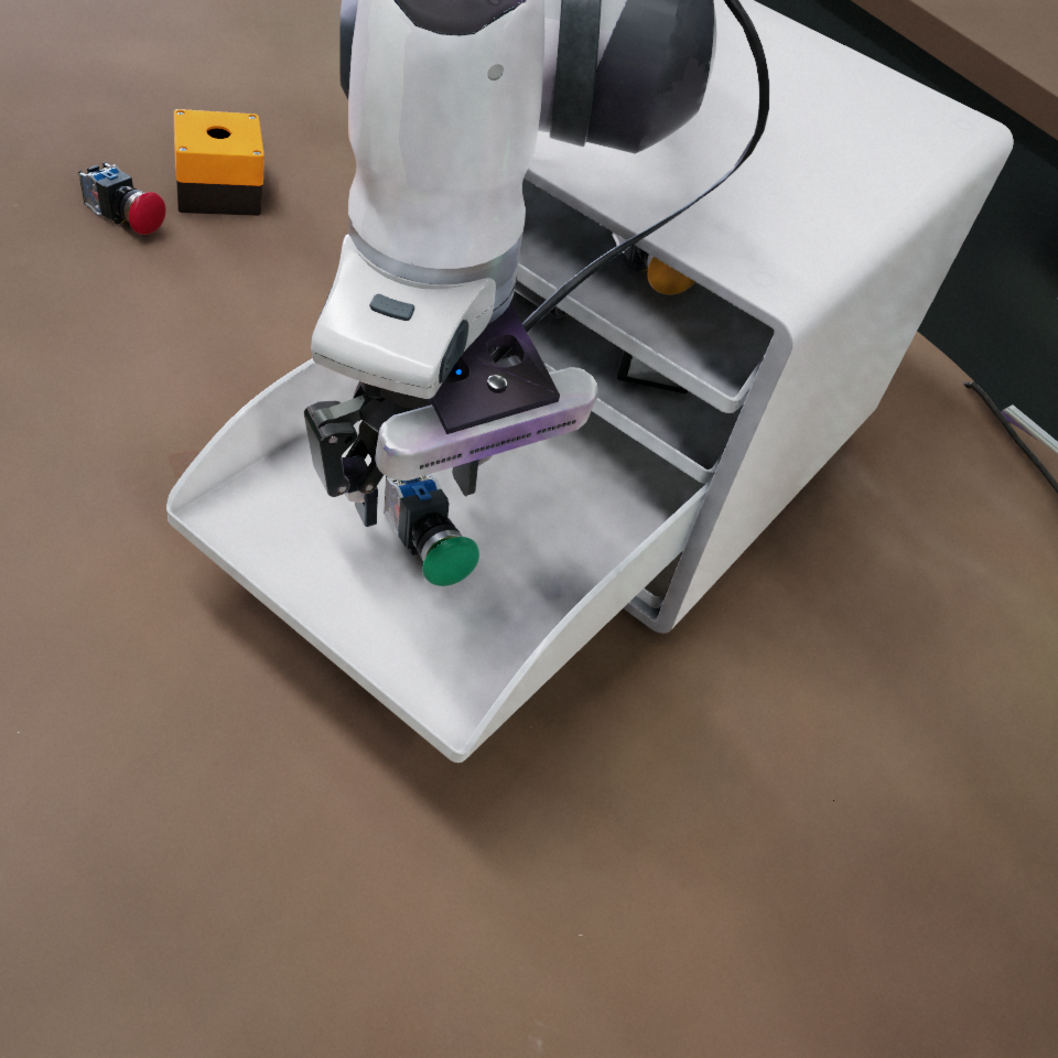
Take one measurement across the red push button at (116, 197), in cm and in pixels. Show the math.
Physical span: about 8.8 cm
Opposite edges: (79, 171), (159, 226)
Span in pixels = sqrt((159 - 79)^2 + (226 - 171)^2) = 97 px
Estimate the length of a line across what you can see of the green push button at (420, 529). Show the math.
Physical span: about 3.6 cm
Opposite edges: (401, 542), (448, 513)
Span in pixels = sqrt((448 - 401)^2 + (542 - 513)^2) = 55 px
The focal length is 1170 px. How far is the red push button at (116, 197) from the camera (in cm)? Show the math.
Depth = focal length * physical span / span in pixels = 1170 * 8.8 / 97 = 106.1 cm
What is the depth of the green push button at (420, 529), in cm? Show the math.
Depth = focal length * physical span / span in pixels = 1170 * 3.6 / 55 = 76.6 cm
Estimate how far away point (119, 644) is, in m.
0.777
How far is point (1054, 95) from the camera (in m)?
1.644
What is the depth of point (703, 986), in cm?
70.0
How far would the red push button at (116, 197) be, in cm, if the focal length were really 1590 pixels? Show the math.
Depth = focal length * physical span / span in pixels = 1590 * 8.8 / 97 = 144.2 cm
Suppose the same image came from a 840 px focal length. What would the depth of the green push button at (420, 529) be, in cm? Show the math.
Depth = focal length * physical span / span in pixels = 840 * 3.6 / 55 = 55.0 cm
